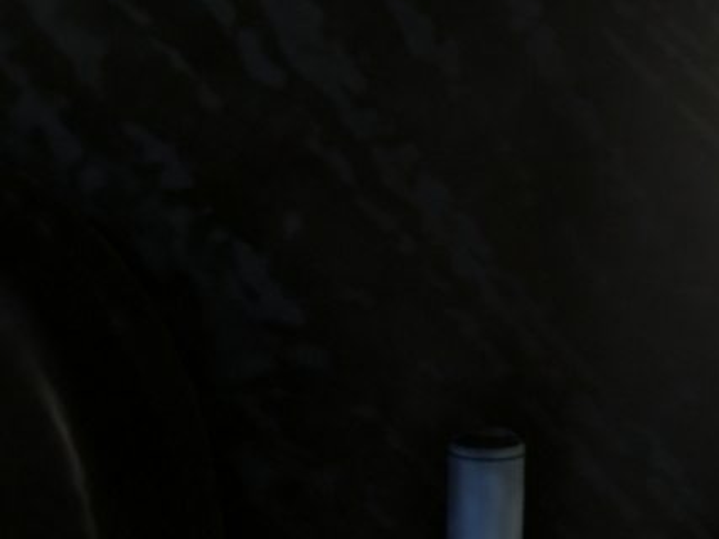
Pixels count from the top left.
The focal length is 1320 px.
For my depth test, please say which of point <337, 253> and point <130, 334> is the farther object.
Point <337, 253>
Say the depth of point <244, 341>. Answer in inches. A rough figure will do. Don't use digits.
Seven inches
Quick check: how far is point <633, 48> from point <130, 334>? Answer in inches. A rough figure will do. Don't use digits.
Three inches
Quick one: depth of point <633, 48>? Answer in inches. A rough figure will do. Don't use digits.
Seven inches
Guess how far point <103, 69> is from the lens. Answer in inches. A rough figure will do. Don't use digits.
Seven inches
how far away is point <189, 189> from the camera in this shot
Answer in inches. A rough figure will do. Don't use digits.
Seven inches
